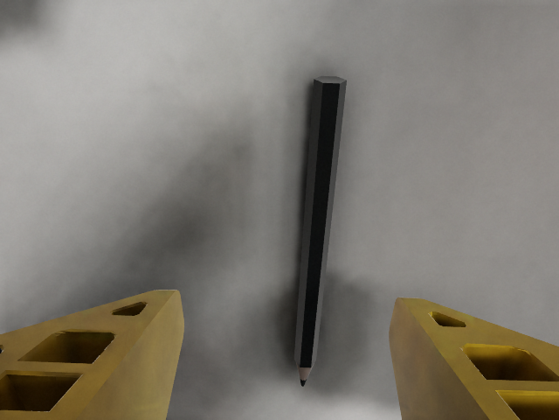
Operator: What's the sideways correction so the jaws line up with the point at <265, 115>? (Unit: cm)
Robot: Approximately 0.5 centimeters left.
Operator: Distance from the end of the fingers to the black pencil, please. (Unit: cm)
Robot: Estimated at 2.4 centimeters.
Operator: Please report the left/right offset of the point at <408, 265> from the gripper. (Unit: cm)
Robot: About 3.6 centimeters right.
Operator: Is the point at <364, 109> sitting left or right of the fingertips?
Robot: Right, no doubt.
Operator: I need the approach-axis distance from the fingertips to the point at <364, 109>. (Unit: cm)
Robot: Roughly 3.1 centimeters.
